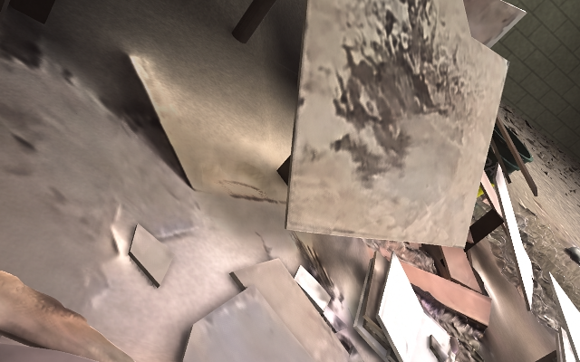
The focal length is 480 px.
Quick one: depth of the large stained board at [396, 166], in inches?
37.0 inches
What's the range from the camera to pixel [555, 272], in inches?
74.6 inches
Pick the nearer of the grey tile shard at [144, 243] and the large white triangular tile at [571, 314].
The grey tile shard
How far away from the viewer does pixel [153, 263] sit, in inches?
27.8 inches
How much farther into the scene does pixel [541, 310] lie than pixel [199, 326], in inches?
35.4 inches
Depth estimate for pixel [97, 18], please. (Unit: inches)
44.7 inches
Estimate the camera's range to pixel [149, 68]. (Unit: inches)
44.0 inches
